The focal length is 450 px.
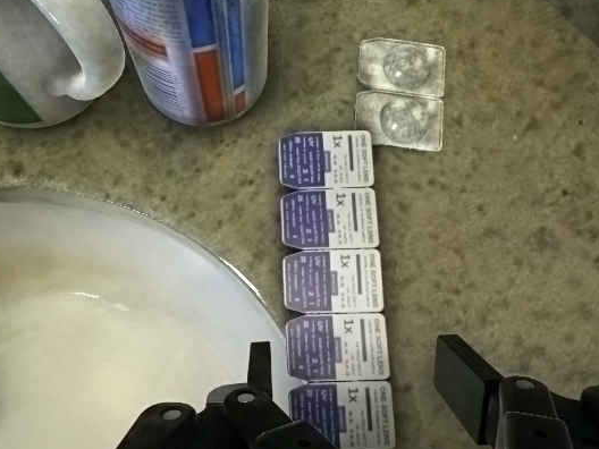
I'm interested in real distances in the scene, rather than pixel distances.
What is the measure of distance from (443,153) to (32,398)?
326 mm

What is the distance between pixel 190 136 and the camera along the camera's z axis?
9.11 inches

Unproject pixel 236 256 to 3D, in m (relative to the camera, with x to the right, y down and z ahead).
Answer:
(-0.031, 0.017, 0.212)

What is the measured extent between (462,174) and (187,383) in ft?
0.707

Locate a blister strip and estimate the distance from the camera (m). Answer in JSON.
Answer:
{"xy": [330, 211], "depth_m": 0.214}

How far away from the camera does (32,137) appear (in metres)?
0.224

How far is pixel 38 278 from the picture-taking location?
1.051 feet

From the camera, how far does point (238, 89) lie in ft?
0.708

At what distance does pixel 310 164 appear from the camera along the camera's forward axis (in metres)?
0.222

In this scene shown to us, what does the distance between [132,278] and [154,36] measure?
0.582 feet

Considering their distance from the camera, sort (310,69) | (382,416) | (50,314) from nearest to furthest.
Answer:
(382,416), (310,69), (50,314)

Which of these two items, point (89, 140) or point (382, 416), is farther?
point (89, 140)

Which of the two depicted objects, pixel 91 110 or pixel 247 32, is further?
pixel 91 110

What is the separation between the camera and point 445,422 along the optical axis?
19.4 cm

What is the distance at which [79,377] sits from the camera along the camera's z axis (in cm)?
31.8

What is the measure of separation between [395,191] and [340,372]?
9.3 cm

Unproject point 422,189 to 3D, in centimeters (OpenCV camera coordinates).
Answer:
(5.9, -1.5, 23.2)

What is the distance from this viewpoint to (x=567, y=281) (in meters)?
0.222
